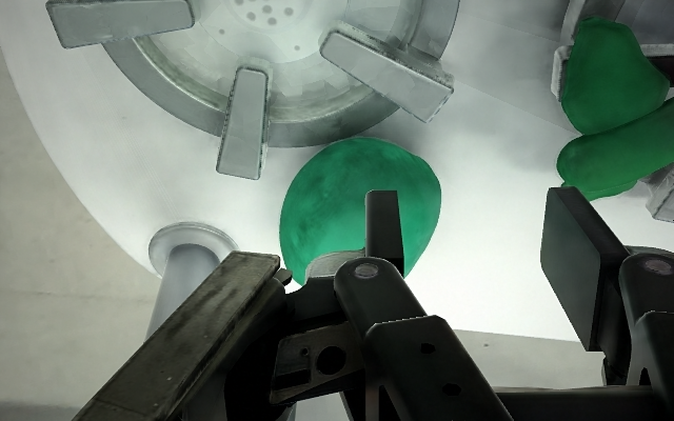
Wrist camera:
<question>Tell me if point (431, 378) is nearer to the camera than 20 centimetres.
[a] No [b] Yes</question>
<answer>[b]</answer>
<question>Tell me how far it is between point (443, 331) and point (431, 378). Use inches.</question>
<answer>0.4 inches</answer>
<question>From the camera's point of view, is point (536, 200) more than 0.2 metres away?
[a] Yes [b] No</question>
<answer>[a]</answer>
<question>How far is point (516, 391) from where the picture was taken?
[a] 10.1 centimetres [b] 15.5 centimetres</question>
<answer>[a]</answer>
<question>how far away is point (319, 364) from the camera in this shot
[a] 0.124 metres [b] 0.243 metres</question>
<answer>[a]</answer>
